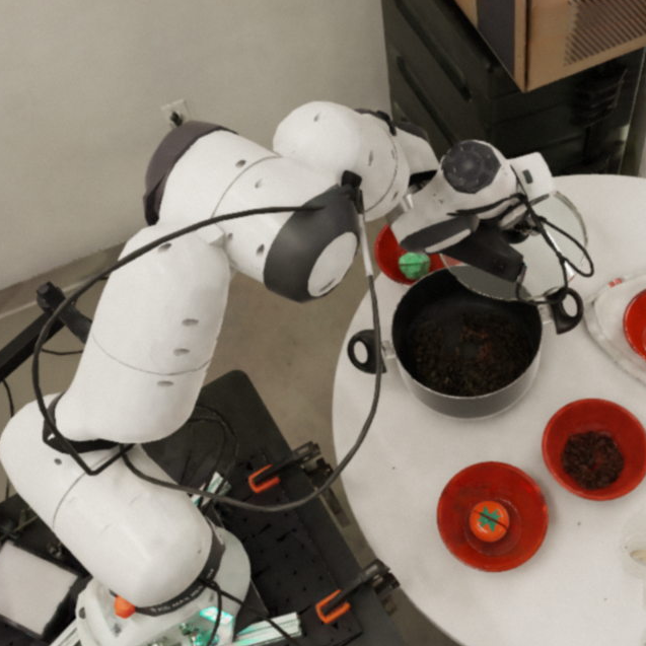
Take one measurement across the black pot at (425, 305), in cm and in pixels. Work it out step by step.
Physical size ~ 25.3 cm
Opposite edges: (414, 282), (535, 375)
Size in pixels = sqrt((535 - 414)**2 + (375 - 282)**2) = 153 px
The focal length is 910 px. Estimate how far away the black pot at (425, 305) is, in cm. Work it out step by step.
Depth = focal length * physical size / size in pixels = 910 * 25.3 / 153 = 150.5 cm
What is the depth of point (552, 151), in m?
1.932
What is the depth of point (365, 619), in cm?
118.4
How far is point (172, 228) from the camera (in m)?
0.786
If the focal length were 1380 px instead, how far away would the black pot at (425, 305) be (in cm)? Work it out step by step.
Depth = focal length * physical size / size in pixels = 1380 * 25.3 / 153 = 228.2 cm
